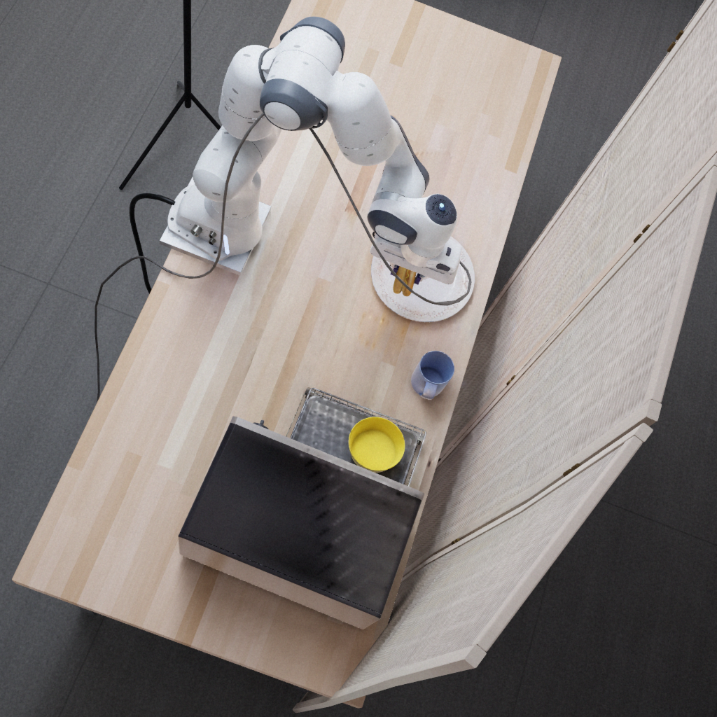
quick check: the black toaster oven located at [309, 503] or the spot at pixel [567, 615] closer to cam?
Answer: The black toaster oven located at [309, 503], I think.
Which is nearer to the camera, would you say: the spot at pixel [234, 126] or the spot at pixel [195, 201]?
Answer: The spot at pixel [234, 126] is closer.
I need the actual distance from the spot at pixel [582, 466] to the black toaster oven located at [309, 503], not the on-screen one. Answer in feet.
Answer: Close to 2.3 feet.
Depth to the blue mug located at [432, 374], please. Answer in feet.
Answer: Around 7.2 feet.
Please identify which of the yellow bowl located at [384, 449] and the spot at pixel [42, 17] is nearest the camera.
Answer: The yellow bowl located at [384, 449] is in front.
Figure out whether the spot at pixel [582, 466] or the spot at pixel [697, 619] is nearer the camera.
Answer: The nearer one is the spot at pixel [582, 466].
Guess how far the spot at pixel [694, 601] is from the lens. Answer in feet.
Answer: Maybe 9.6 feet.
